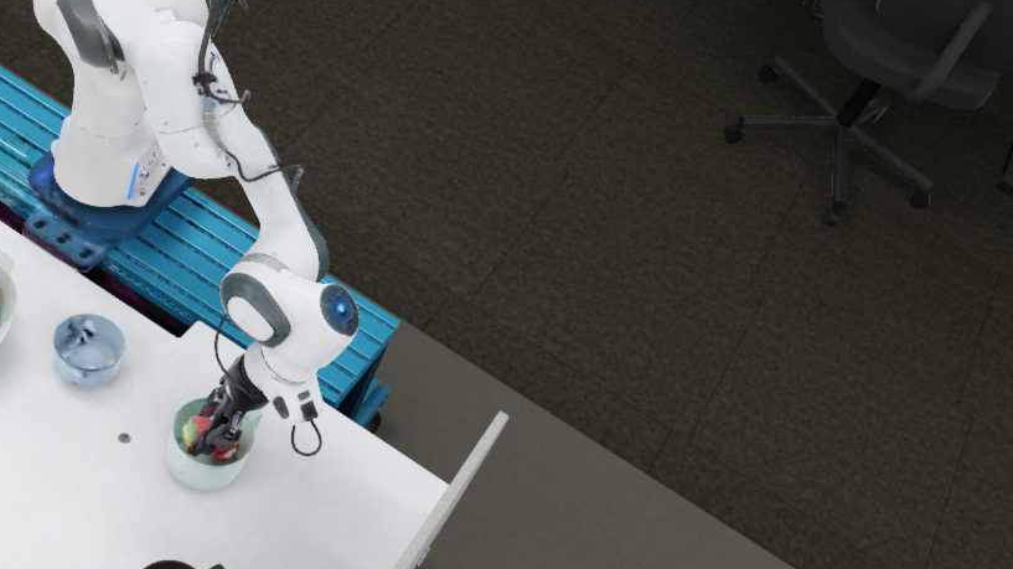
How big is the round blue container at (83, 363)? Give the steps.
Actual size ≈ 11.9 cm
Opposite edges: (88, 313), (88, 386)
Apparent size = 386 - 313 = 73 px
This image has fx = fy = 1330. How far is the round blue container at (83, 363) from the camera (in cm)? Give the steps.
Distance from the camera = focal length · actual size / apparent size = 1330 · 11.9 / 73 = 216.8 cm
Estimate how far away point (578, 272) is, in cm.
336.0
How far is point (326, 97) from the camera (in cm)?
350.5
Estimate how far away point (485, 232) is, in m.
3.357
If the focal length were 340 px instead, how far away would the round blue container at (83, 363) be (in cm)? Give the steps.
Distance from the camera = focal length · actual size / apparent size = 340 · 11.9 / 73 = 55.4 cm
